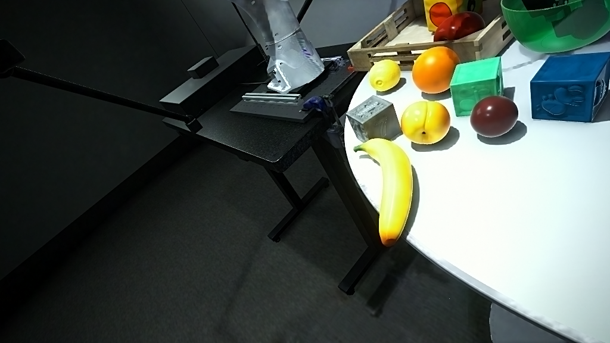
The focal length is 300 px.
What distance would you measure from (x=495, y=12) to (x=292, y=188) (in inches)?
58.41

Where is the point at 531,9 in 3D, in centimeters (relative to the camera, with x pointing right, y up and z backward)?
(30.5, 21.8, -39.9)

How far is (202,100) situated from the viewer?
51.34 inches

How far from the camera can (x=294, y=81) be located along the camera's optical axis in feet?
2.925

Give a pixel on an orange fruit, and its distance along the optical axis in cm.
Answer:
(438, 59), 44.8 cm

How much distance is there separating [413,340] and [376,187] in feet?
3.601

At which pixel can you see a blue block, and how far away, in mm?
(587, 80), 300 mm

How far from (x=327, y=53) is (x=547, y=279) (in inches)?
41.82

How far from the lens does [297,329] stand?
4.833 ft

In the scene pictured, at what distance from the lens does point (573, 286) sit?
0.753 ft

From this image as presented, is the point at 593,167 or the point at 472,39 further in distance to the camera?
the point at 472,39

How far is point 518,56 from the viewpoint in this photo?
468 millimetres

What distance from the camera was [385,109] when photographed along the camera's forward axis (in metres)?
0.436

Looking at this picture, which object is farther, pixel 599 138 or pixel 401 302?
pixel 401 302

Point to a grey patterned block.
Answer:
(371, 117)

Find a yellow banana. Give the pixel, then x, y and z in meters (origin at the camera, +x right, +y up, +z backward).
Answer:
(392, 221), at (0.096, -0.054, -0.325)

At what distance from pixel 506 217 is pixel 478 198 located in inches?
1.37

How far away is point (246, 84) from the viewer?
4.433 feet

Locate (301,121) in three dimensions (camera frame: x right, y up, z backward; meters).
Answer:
(-0.010, 0.135, -0.803)

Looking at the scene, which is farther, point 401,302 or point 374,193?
point 401,302

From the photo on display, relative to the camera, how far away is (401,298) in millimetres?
1347

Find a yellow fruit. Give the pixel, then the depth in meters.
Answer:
(430,131), 0.383 meters

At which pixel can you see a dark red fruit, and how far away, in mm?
(500, 112), 338 mm
